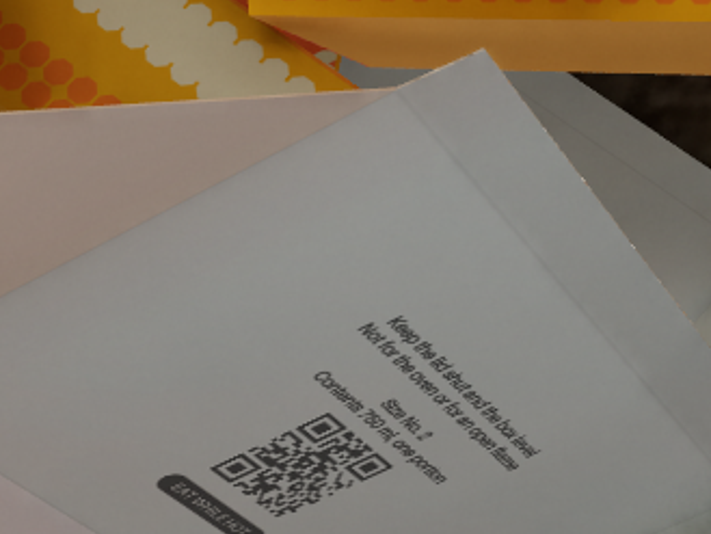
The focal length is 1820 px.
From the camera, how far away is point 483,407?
1.161ft

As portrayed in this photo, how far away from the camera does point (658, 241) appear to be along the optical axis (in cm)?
52.8

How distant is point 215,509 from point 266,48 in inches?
4.19

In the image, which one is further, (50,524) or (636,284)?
(50,524)

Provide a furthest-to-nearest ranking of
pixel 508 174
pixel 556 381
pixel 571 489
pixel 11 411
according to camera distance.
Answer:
pixel 571 489, pixel 556 381, pixel 11 411, pixel 508 174

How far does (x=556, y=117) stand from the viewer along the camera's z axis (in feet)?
1.799

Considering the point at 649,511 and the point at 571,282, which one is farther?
the point at 649,511

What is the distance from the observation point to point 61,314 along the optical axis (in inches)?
12.04

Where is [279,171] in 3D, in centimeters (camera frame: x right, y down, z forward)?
(-1.2, -1.5, 28.8)

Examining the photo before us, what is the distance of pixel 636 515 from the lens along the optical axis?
0.400m

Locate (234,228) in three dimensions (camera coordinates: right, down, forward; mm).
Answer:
(-20, -6, 297)

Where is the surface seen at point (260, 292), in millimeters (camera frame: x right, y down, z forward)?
(-16, 4, 312)

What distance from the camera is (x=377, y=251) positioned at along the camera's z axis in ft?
1.013

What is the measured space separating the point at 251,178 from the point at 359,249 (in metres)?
0.028

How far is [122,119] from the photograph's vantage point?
267 mm

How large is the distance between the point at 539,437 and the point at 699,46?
0.102m

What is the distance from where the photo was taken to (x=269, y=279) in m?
0.309

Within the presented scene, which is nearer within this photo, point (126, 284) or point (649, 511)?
point (126, 284)

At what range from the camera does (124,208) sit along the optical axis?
0.939 feet

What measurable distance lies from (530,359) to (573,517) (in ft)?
0.215

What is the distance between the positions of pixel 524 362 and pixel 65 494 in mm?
91

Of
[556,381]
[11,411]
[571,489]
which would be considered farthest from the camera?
[571,489]

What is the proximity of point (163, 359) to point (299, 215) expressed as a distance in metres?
0.043
